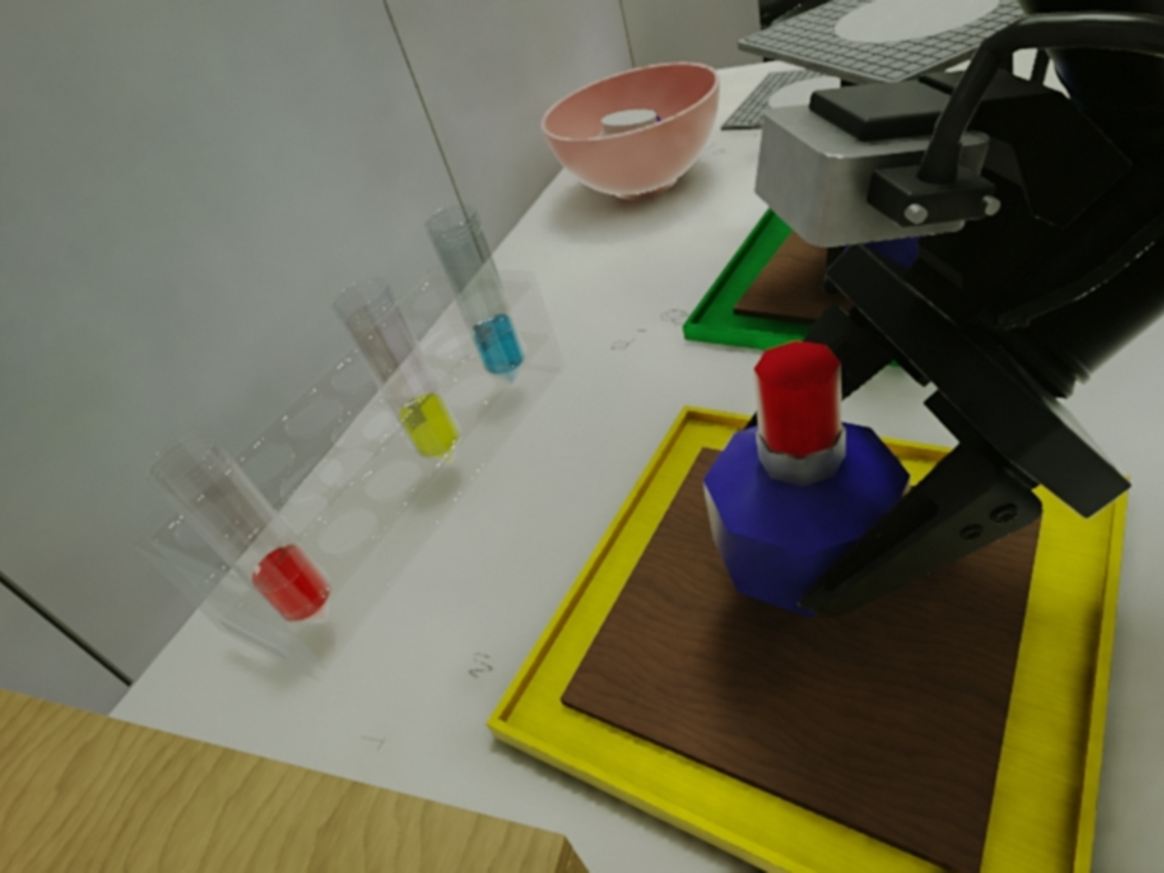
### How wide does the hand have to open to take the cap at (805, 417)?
25 millimeters

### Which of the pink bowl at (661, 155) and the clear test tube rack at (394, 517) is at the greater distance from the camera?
the pink bowl

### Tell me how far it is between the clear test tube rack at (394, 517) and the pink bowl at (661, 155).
361 millimeters

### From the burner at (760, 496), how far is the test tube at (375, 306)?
202 millimeters

